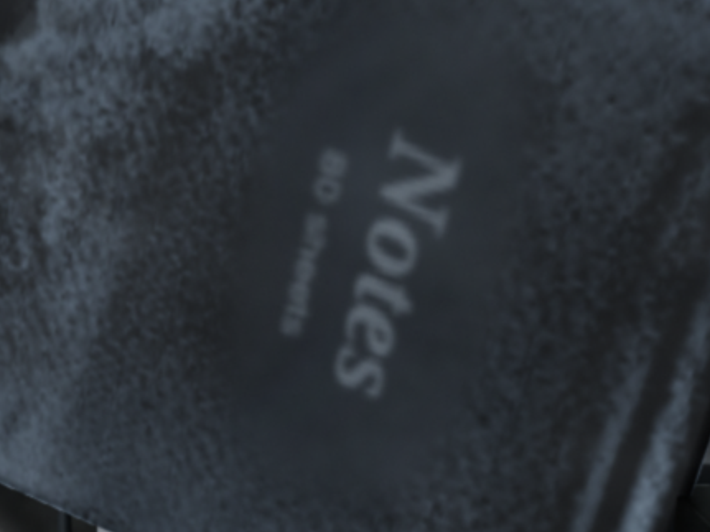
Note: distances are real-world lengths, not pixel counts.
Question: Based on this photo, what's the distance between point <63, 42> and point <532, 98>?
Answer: 5.2 centimetres.

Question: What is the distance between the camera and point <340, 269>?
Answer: 12.0 centimetres.

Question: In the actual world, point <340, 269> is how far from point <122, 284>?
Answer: 2.6 centimetres.

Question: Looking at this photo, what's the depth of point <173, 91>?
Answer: 12.0 centimetres.

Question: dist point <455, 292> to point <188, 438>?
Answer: 3.6 centimetres.

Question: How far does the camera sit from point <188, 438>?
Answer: 12.8 centimetres.

